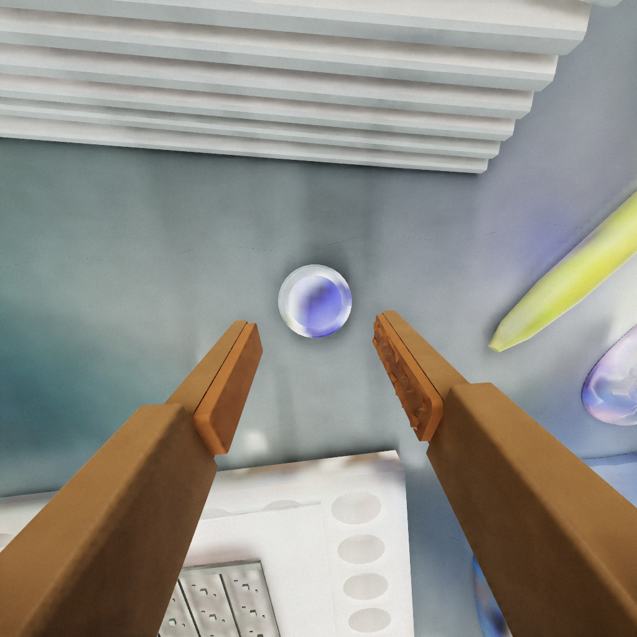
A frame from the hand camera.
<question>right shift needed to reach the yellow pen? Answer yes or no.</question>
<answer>Yes.</answer>
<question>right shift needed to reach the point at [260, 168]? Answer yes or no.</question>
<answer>No.</answer>
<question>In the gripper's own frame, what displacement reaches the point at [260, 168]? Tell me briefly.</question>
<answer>You'd move 23 mm left, 53 mm up and 49 mm forward.</answer>
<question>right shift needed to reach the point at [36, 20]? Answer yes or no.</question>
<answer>No.</answer>
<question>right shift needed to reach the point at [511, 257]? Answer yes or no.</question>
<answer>Yes.</answer>
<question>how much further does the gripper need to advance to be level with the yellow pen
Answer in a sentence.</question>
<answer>Looking down the gripper's axis, the fingertips are behind the yellow pen by 18 mm.</answer>
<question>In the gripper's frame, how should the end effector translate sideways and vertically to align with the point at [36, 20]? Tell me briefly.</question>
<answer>Shift 67 mm left and 78 mm up.</answer>
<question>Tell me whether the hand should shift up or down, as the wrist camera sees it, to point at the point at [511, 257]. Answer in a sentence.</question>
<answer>To face the point at [511, 257] head-on, the arm should shift in its camera frame up.</answer>
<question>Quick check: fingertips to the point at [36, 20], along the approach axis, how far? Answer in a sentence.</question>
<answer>In the pointing direction, the distance still to close between the jaws and the point at [36, 20] is 22 mm.</answer>
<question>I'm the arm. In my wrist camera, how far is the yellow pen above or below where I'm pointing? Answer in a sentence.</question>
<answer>The TCP, moving up or down in the tool frame to center on the yellow pen, needs to go 8 mm up.</answer>
